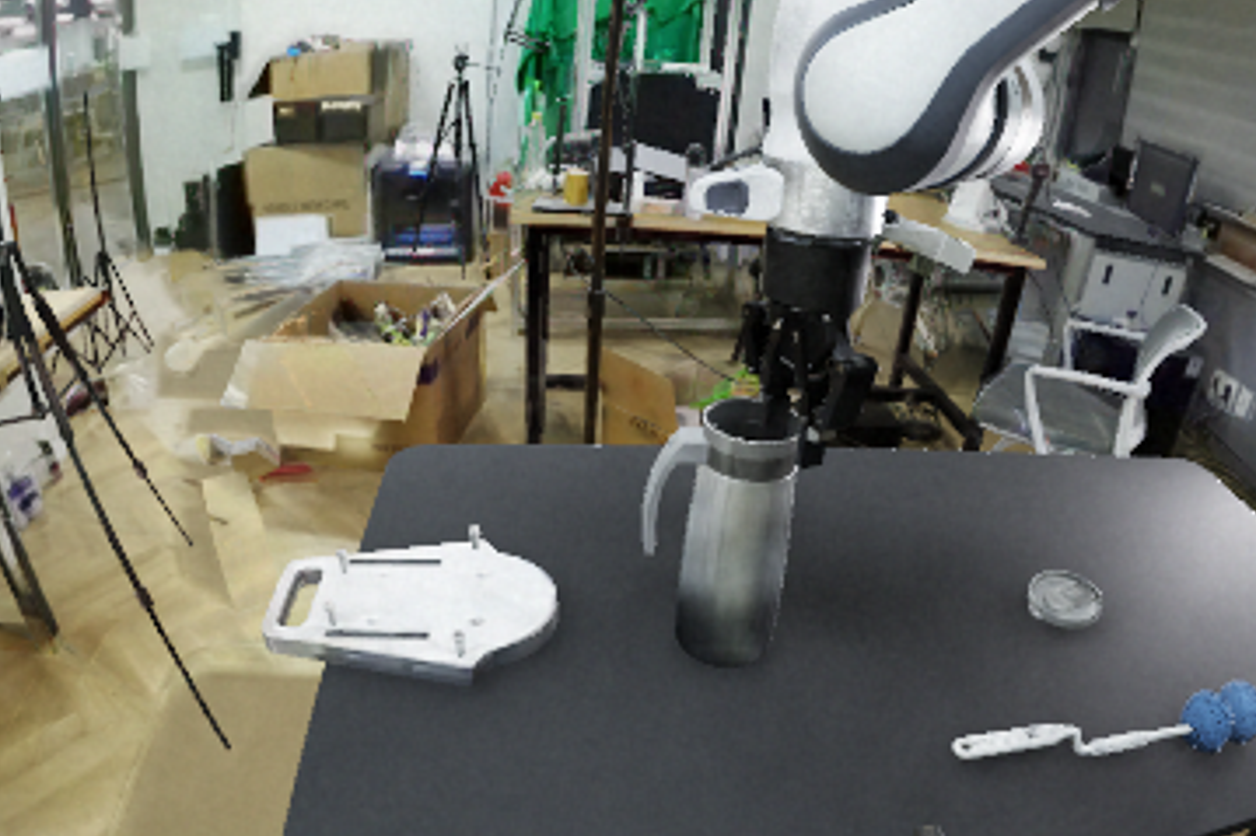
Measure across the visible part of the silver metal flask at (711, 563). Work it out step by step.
Physical size ≈ 23.5 cm
Endpoints: (702, 660), (728, 398)
Size in the image = √((728 - 702)² + (660 - 398)²) = 263 px
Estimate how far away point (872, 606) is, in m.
0.834
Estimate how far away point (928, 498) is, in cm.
103.5
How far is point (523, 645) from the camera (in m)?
0.711
